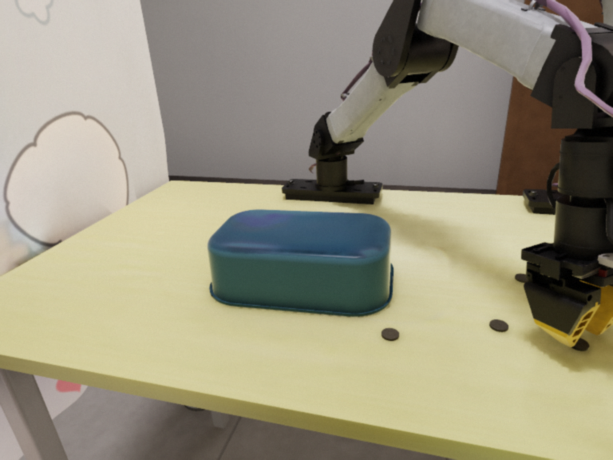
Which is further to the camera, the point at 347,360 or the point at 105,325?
the point at 105,325

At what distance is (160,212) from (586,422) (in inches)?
28.75

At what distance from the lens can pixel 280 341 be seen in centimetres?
45.3

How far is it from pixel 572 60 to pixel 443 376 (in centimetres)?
29.4

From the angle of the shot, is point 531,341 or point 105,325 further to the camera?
point 105,325

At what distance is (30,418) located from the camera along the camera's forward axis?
1.936 feet

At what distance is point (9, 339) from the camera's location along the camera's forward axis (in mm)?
477

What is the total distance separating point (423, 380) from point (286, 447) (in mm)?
924

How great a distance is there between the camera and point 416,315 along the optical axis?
0.483m

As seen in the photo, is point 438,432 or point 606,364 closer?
point 438,432

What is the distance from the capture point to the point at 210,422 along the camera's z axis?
1.260 metres

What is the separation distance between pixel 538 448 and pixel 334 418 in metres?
0.159

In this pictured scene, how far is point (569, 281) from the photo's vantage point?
382 mm

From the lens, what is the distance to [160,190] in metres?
0.951

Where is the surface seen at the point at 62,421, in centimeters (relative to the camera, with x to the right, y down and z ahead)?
(-75.3, 59.1, 129.1)

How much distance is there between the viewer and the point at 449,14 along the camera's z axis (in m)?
0.452

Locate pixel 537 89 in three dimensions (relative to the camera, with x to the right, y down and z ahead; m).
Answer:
(0.207, -0.125, 0.374)
